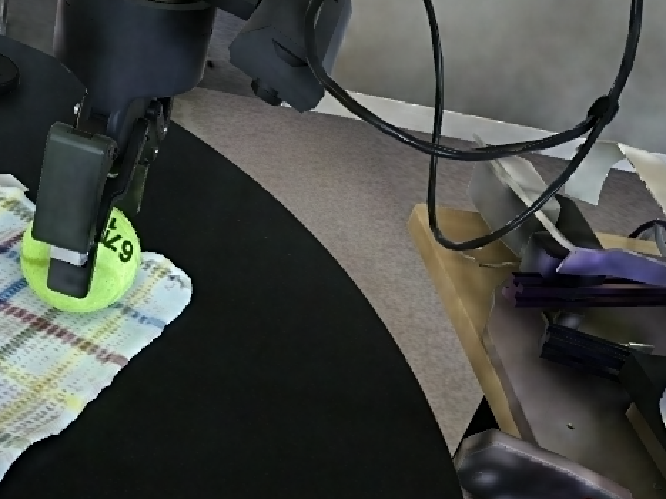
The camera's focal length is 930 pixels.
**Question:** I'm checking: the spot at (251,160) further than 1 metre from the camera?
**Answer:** yes

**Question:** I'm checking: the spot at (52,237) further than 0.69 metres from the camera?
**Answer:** no

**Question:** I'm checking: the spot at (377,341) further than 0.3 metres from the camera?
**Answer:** yes

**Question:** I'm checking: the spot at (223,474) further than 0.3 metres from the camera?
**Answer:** yes

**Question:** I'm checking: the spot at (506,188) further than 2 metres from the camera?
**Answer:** no

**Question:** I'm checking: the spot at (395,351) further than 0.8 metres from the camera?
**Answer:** no

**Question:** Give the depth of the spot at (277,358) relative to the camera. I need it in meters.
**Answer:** 0.567 metres or so.

